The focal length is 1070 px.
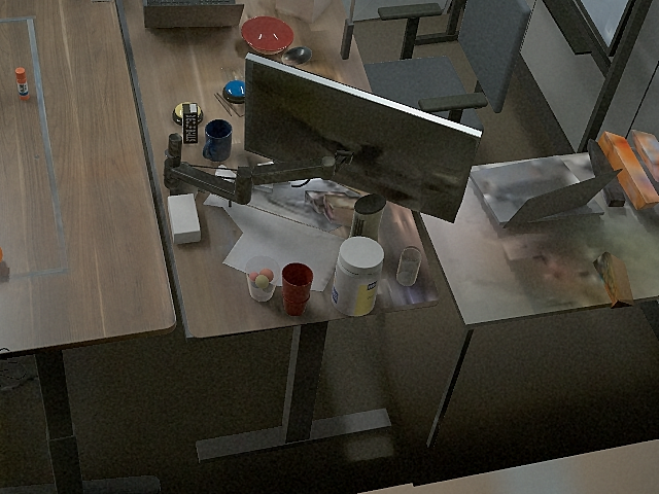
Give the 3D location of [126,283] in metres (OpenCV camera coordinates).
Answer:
(-0.524, 0.094, 2.754)

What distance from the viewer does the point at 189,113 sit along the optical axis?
3078mm

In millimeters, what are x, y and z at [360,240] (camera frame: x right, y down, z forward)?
(80, -17, 2722)

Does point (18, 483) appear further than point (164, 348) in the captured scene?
No

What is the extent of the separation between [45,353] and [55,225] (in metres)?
0.37

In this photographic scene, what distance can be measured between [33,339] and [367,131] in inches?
38.43

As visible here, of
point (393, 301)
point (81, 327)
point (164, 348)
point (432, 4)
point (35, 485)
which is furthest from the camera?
point (432, 4)

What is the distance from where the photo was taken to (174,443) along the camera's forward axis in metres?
3.45

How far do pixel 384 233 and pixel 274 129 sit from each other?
0.44 meters

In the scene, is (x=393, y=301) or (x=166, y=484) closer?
(x=393, y=301)

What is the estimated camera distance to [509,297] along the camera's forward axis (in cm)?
307.1

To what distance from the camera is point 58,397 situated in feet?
9.29

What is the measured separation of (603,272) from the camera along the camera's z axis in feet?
10.26

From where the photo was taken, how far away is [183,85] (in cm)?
333.1

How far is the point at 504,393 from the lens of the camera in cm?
369.3

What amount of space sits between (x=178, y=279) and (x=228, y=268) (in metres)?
0.14

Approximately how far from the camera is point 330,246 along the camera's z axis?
296.6 centimetres
